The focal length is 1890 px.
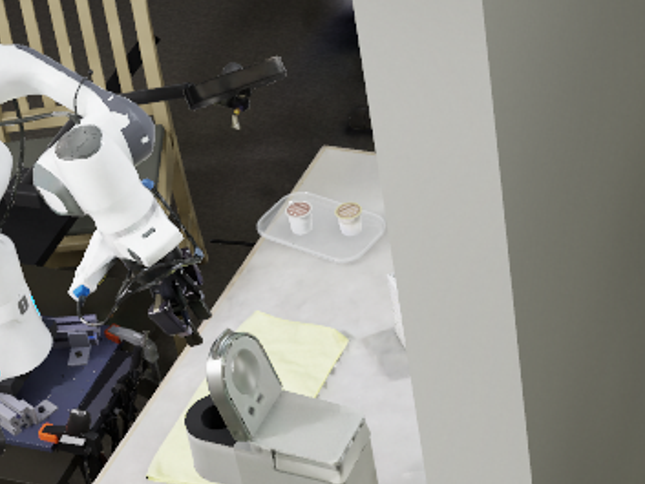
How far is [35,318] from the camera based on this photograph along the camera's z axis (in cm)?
318.8

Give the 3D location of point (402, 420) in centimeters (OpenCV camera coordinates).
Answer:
(12.9, 28.7, 303.7)

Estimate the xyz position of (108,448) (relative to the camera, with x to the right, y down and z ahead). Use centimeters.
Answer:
(-47.4, 45.8, 418.1)

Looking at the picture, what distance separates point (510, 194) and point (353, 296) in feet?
5.643

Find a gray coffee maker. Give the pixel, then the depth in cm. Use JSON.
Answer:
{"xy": [311, 455], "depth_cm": 258.3}

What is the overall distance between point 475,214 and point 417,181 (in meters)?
0.056

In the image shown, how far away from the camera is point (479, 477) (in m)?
1.800

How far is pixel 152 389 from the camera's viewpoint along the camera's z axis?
331.7 cm

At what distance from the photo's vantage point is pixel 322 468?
8.499ft

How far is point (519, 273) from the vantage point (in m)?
1.638

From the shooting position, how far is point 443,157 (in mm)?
1563

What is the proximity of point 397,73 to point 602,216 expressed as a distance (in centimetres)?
39.7

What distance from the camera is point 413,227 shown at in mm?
1627

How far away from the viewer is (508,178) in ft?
5.153

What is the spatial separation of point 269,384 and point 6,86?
558 millimetres

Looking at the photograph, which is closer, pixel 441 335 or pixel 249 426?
pixel 441 335

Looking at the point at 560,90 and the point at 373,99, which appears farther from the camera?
the point at 560,90
